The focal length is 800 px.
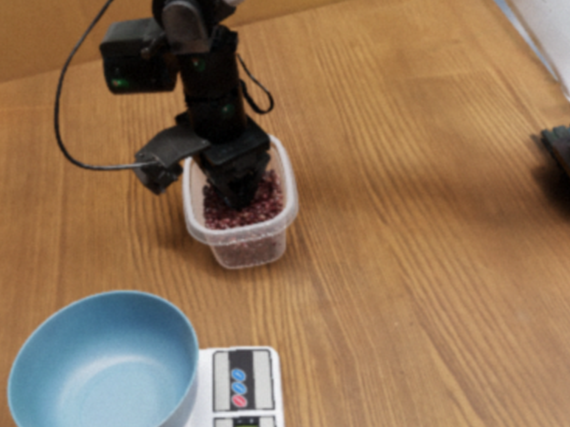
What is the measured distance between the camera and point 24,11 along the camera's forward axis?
114.8 centimetres

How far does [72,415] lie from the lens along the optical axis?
2.328ft

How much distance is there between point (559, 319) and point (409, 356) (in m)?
0.15

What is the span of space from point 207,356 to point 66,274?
0.767 ft

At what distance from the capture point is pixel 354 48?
114.6 centimetres

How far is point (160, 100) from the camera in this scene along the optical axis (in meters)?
1.12

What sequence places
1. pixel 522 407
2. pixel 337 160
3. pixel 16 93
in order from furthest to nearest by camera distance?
pixel 16 93 → pixel 337 160 → pixel 522 407

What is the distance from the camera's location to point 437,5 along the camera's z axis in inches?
47.15

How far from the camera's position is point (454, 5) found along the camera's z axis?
46.89 inches

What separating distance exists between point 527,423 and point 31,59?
34.78 inches

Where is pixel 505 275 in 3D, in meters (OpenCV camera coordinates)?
(0.220, 0.063, 0.818)

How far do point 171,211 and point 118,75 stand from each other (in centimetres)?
23.2

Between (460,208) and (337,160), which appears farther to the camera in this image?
(337,160)

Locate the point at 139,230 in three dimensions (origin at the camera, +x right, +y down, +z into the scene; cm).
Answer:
(-17.4, 2.0, 93.5)

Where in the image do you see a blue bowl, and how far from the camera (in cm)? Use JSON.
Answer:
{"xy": [90, 370], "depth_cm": 74.1}

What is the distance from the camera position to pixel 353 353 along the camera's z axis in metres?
0.77

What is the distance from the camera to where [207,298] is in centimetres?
84.5

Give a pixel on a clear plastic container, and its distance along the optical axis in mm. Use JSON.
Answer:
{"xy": [238, 255], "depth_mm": 847}
